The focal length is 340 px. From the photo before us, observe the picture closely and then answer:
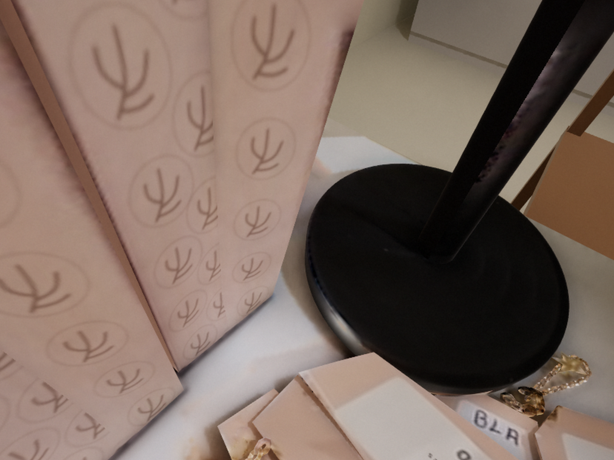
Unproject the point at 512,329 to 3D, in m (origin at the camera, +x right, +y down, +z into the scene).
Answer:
(0.080, 0.038, 0.129)

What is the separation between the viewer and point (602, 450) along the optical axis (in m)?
0.111

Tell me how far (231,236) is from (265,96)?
4.5 centimetres

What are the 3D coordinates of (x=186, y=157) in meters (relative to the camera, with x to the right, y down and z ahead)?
(-0.024, -0.015, 0.069)

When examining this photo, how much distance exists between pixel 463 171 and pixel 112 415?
0.134 meters

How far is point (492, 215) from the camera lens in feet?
0.544

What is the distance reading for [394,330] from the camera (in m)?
0.126

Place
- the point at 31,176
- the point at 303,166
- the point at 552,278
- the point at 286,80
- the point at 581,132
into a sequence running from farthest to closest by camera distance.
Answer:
the point at 581,132 > the point at 552,278 > the point at 303,166 > the point at 286,80 > the point at 31,176

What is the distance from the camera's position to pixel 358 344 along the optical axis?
125mm

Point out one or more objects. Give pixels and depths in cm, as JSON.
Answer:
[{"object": "black stand", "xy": [441, 293], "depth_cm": 13.7}]

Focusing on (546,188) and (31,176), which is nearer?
(31,176)

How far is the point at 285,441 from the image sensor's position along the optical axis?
99 millimetres

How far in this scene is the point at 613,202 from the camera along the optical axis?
0.646m

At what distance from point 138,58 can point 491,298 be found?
143 millimetres

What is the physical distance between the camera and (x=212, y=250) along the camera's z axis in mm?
98

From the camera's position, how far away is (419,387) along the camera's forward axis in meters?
0.111

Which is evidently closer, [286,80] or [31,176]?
[31,176]

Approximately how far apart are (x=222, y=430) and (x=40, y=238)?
81mm
